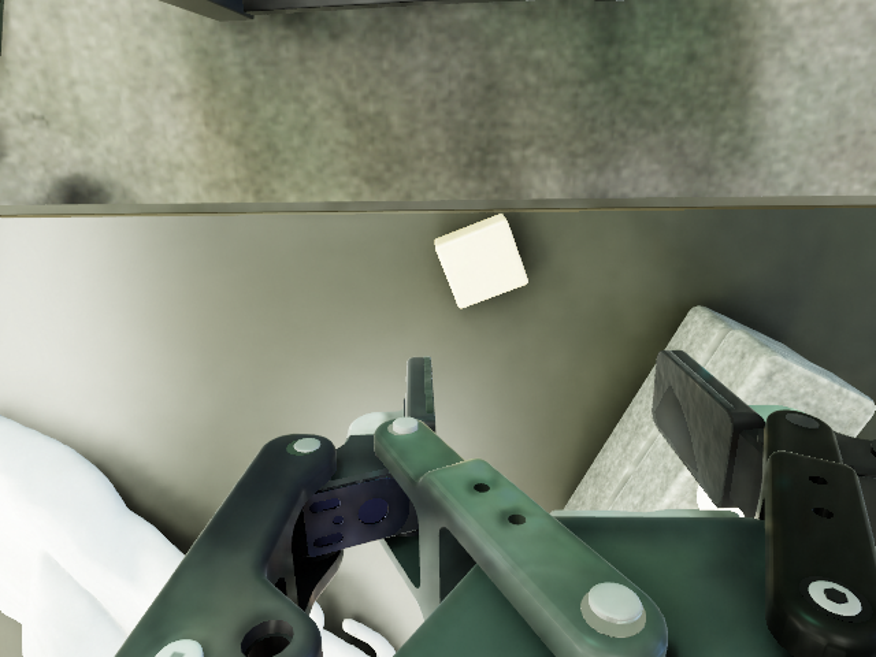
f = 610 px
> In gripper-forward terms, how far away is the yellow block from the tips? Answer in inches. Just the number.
3.8
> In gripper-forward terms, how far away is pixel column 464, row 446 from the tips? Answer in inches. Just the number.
4.5
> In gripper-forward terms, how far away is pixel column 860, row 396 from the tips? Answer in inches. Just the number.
2.0
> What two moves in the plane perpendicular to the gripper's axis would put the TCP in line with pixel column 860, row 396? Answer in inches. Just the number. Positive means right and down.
5.2, 1.2
